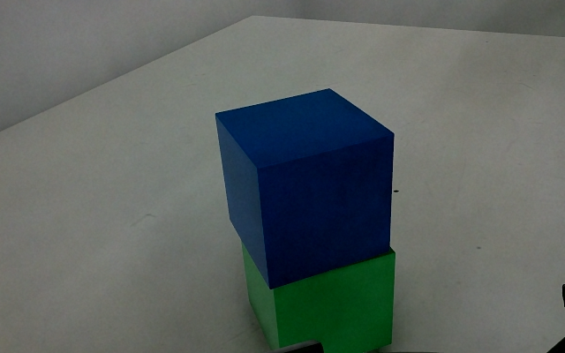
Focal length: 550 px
How far away does the blue cube @ 315,144 sit from the point where this was shot?
[1] 11.6 centimeters
[2] 18.2 centimeters
2
Please tell me the depth of the spot at pixel 344,318 as seen from the camera.
[1] 21.7 centimeters
[2] 80.7 centimeters
[3] 33.6 centimeters
[4] 52.1 centimeters
1
Please estimate how far the spot at pixel 433,326 lies from the blue cube @ 315,144.
[1] 2.7 centimeters
[2] 11.3 centimeters
[3] 1.3 centimeters
[4] 5.5 centimeters
2
How much more remote from the camera is the spot at pixel 189,202 than the spot at pixel 228,117?
[1] 27.1 centimeters
[2] 14.0 centimeters
[3] 52.4 centimeters
[4] 101.5 centimeters
2
How much distance separates the camera from the spot at pixel 53,333?
[1] 77.5 centimeters
[2] 25.5 centimeters
[3] 44.4 centimeters
[4] 135.3 centimeters
2
What's the z-distance of the spot at pixel 213,70 from the camera?
[1] 57.0 centimeters
[2] 124.9 centimeters
[3] 26.0 centimeters
[4] 274.0 centimeters
1
camera to the spot at pixel 112,141 distance pls
[1] 25.1 centimeters
[2] 43.4 centimeters
2
